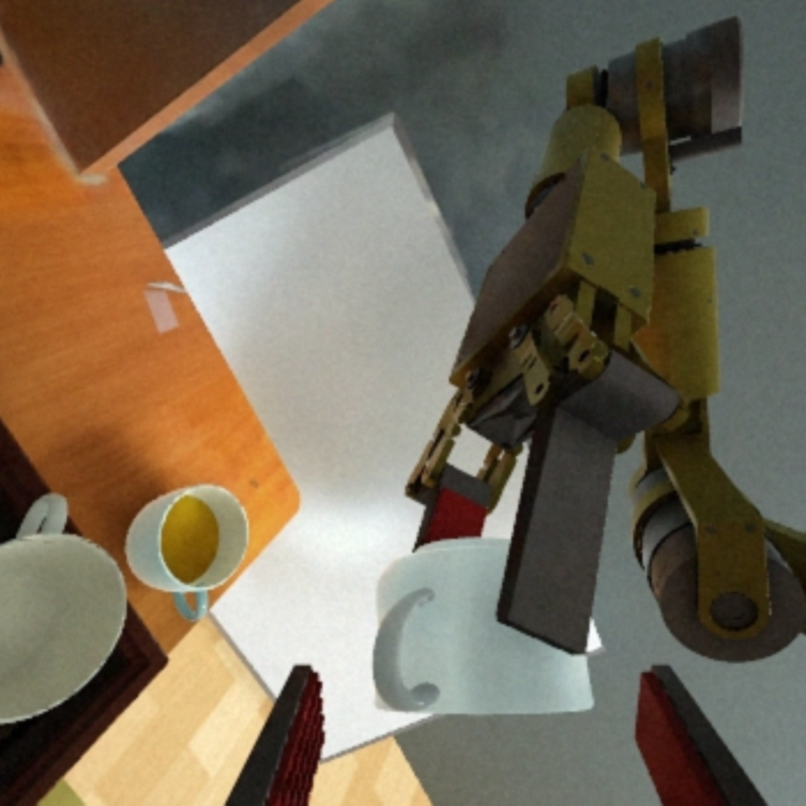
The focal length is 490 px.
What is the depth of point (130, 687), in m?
0.241
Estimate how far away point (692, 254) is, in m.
0.323
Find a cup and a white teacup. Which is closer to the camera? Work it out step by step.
Cup: pixel (203, 535), depth ≈ 32.4 cm
White teacup: pixel (436, 634), depth ≈ 12.0 cm
Comparison: 12.0 < 32.4
Closer to the camera: white teacup
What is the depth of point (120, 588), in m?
0.214
